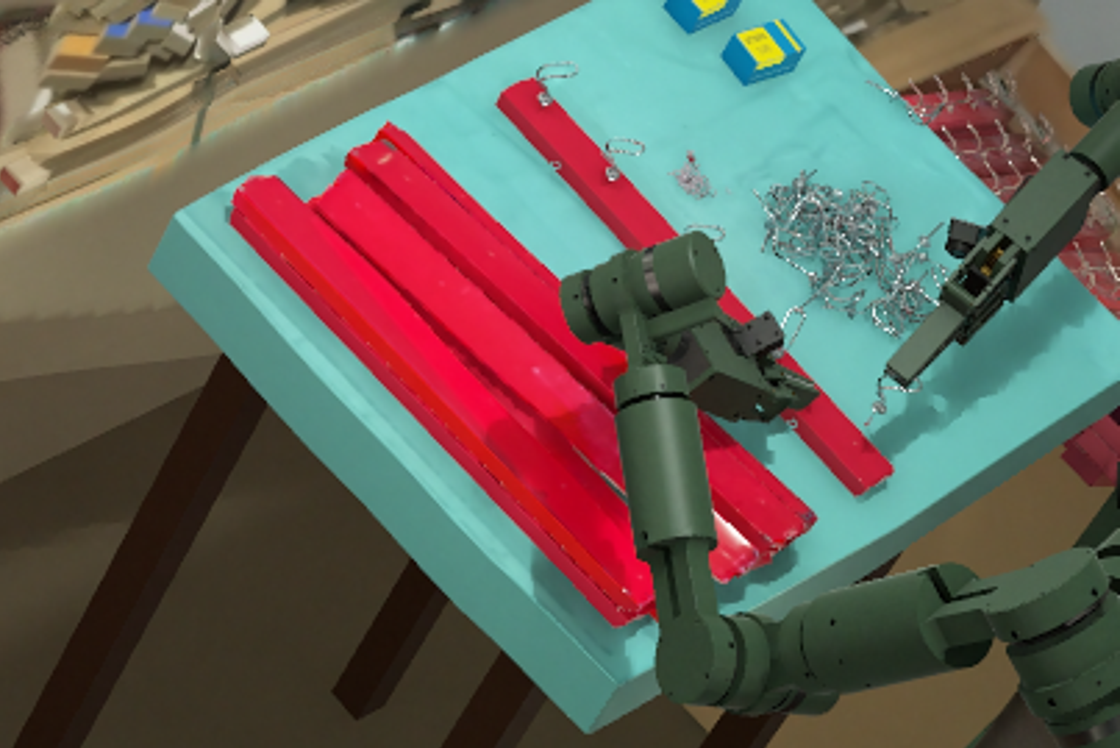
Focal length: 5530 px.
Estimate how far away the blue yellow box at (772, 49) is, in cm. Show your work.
Physical size ≈ 6.8 cm
Edges: (726, 63), (799, 41)
Size in pixels = √((799 - 726)² + (63 - 41)²) = 76 px
Distance from the camera = focal length · physical size / size in pixels = 5530 · 6.8 / 76 = 494.8 cm
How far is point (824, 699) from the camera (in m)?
4.119
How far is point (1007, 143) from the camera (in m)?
5.278
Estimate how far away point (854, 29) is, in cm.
565.5
